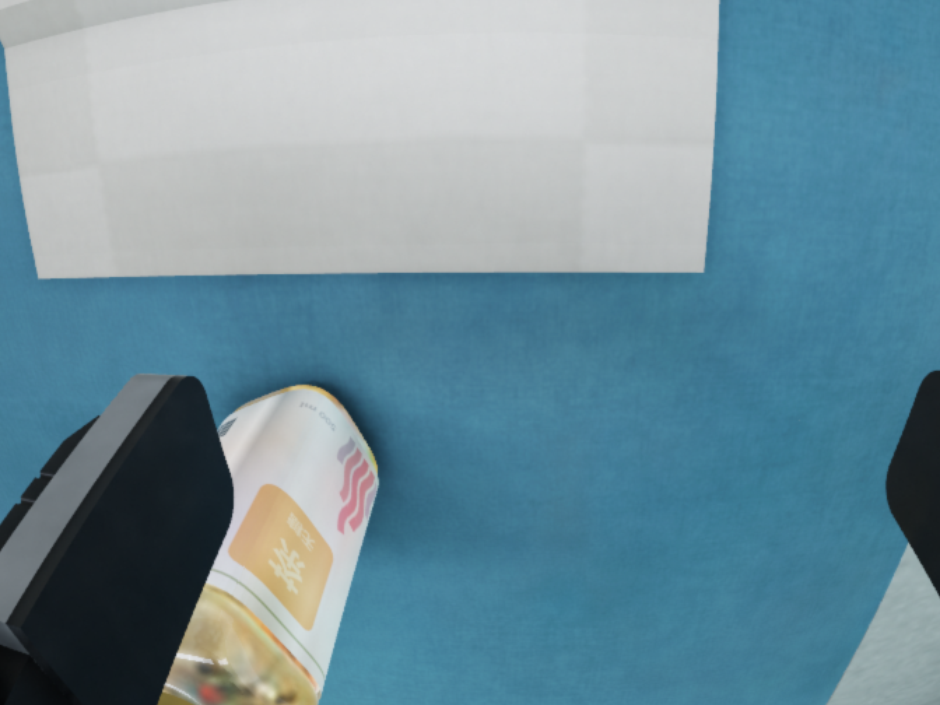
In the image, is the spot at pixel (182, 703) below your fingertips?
Yes.

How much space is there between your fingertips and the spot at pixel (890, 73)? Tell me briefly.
23 centimeters, roughly.

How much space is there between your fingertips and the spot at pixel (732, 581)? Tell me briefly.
29 centimeters, roughly.

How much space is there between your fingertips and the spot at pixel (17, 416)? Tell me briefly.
35 centimeters, roughly.

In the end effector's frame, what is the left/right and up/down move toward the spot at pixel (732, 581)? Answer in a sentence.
Move the gripper 11 centimeters right and 23 centimeters down.

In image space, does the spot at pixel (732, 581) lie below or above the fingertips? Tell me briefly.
The spot at pixel (732, 581) appears below the fingertips in the photo.

